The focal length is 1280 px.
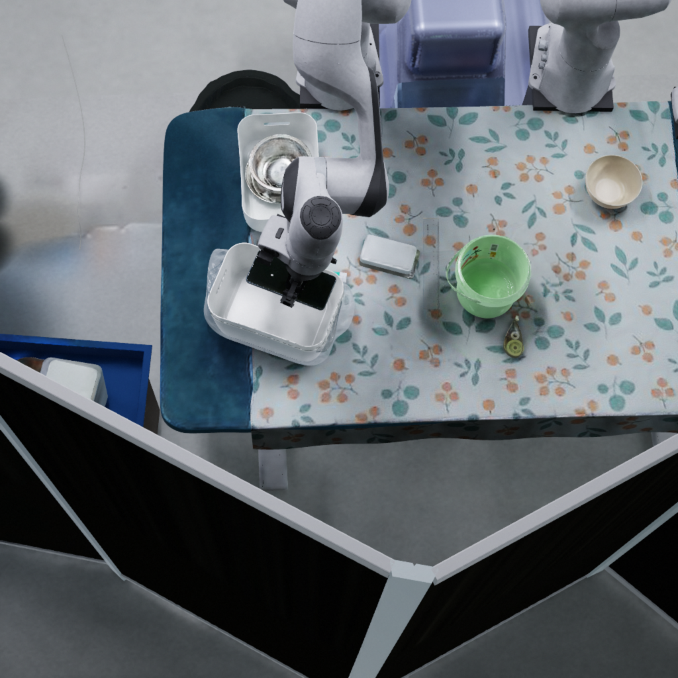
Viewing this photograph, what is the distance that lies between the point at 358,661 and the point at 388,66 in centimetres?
154.3

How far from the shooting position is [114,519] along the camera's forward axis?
85.64 inches

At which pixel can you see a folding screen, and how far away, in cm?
[186,526], 183.2 cm

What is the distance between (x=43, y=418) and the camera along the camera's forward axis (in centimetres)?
162.1

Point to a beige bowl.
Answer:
[610, 187]

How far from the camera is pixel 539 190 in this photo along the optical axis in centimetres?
267.6

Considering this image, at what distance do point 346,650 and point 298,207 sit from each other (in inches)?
29.71

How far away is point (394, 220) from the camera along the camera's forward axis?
8.669 feet

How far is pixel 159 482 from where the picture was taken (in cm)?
161.3

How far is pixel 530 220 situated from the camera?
2.652 m

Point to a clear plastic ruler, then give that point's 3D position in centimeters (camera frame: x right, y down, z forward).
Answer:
(428,263), at (18.3, -15.3, 260.9)

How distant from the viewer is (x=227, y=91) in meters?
3.304

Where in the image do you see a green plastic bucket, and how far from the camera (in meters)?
(507, 268), 2.594 meters

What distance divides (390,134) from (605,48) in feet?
1.561

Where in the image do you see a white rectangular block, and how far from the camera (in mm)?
[392, 251], 2595 mm

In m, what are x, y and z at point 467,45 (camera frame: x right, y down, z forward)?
(0.283, -0.646, 2.813)

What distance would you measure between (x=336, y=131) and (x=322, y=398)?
593 millimetres

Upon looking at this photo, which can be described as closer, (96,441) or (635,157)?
(96,441)

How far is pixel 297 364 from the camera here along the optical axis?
252.9cm

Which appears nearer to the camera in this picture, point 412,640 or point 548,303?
point 412,640

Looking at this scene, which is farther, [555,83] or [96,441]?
[555,83]

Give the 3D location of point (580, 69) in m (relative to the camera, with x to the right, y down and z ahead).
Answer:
(0.491, -0.549, 2.600)
